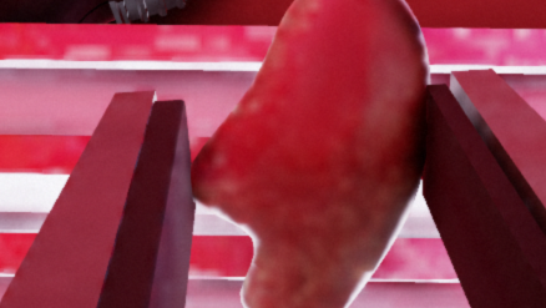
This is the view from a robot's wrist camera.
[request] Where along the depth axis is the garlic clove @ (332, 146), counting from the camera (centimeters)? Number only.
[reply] 7.8
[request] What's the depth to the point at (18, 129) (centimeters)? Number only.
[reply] 13.8
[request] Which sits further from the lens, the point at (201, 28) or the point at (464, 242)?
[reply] point at (201, 28)
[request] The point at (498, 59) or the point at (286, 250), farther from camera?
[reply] point at (498, 59)
